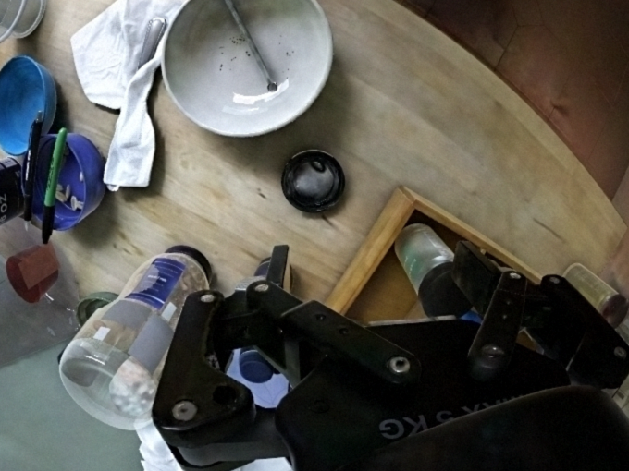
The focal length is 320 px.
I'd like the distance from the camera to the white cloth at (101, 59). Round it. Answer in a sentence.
Along the camera's viewing axis, the white cloth at (101, 59) is 26 cm out.
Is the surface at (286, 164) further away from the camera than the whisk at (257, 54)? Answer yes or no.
yes
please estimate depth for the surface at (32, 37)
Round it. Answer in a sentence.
The z-distance from the camera to the surface at (32, 37) is 23 cm.
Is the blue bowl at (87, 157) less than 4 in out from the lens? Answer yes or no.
no
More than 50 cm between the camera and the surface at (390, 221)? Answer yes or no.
no
